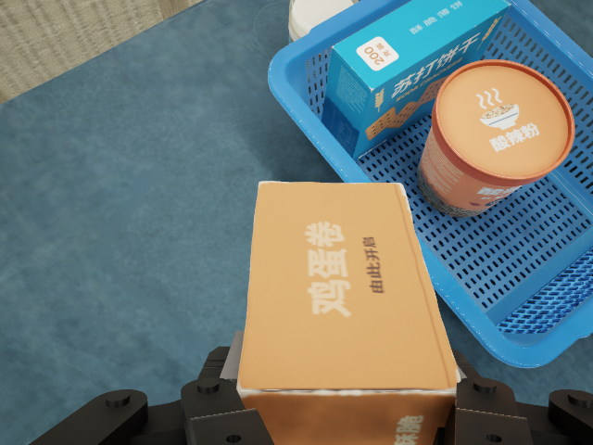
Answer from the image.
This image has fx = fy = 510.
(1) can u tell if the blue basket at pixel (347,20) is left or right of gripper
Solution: right
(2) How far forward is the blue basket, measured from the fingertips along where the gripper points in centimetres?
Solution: approx. 36.4cm
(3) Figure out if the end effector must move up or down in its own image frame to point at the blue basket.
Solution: up
